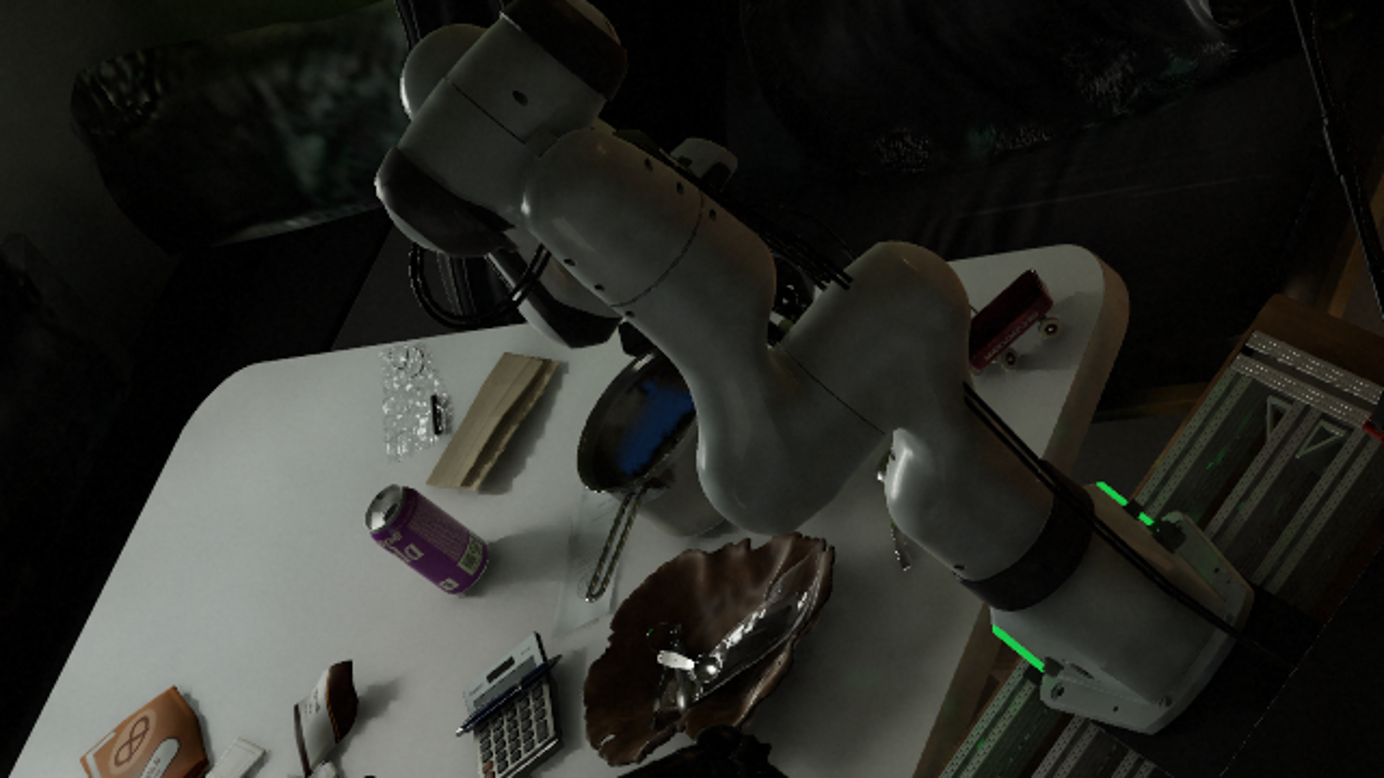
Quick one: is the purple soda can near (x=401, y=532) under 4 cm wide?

No

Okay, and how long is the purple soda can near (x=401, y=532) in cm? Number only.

13

